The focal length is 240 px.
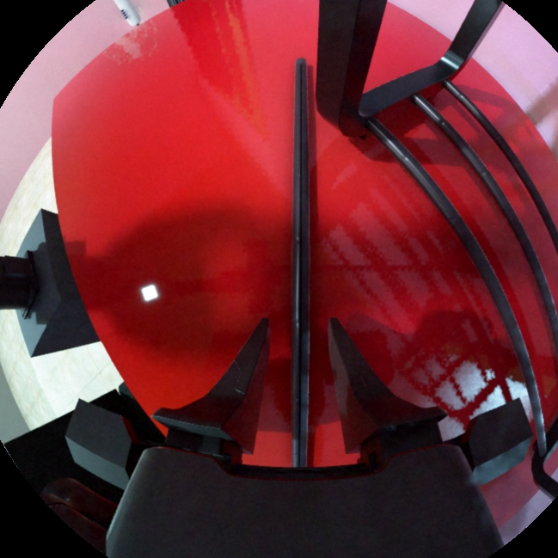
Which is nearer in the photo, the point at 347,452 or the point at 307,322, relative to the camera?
the point at 347,452

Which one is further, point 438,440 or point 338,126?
point 338,126

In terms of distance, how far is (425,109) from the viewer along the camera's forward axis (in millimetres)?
122

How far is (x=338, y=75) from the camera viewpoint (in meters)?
0.074

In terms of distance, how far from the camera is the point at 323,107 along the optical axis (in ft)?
0.343

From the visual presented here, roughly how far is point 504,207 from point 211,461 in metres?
0.214

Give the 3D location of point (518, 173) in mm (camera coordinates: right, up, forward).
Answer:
(212, 95, 115)

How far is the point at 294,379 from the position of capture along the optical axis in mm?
139

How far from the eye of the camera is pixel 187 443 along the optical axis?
6.8 centimetres

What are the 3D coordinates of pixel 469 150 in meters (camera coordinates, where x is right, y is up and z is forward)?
(0.140, 0.097, 0.114)

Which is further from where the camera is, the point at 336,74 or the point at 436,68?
the point at 436,68

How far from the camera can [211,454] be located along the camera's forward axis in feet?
0.225

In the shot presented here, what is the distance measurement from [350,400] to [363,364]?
0.017 meters

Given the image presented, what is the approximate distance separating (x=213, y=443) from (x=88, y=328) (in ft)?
1.058

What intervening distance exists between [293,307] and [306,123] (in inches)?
5.20

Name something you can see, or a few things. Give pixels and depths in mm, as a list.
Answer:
- black metal rack (349, 53): 59 mm
- black metal rod (303, 330): 139 mm

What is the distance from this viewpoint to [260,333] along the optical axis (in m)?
0.117

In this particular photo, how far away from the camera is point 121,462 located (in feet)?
0.155
